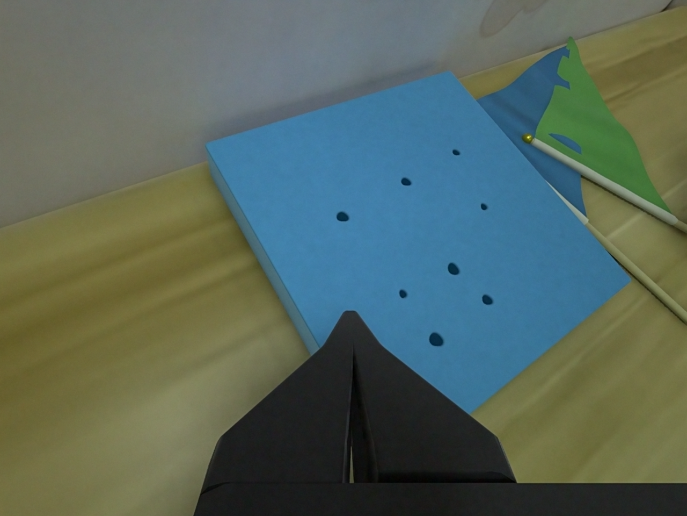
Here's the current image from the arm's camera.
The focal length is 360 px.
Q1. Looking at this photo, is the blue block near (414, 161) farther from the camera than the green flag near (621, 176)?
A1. no

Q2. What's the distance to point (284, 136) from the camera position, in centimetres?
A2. around 22.1 centimetres

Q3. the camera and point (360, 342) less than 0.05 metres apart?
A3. no

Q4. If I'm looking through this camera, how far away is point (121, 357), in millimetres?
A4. around 177 millimetres

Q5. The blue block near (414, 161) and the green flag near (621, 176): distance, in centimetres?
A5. around 20.8 centimetres

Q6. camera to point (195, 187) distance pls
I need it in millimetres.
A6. around 225 millimetres

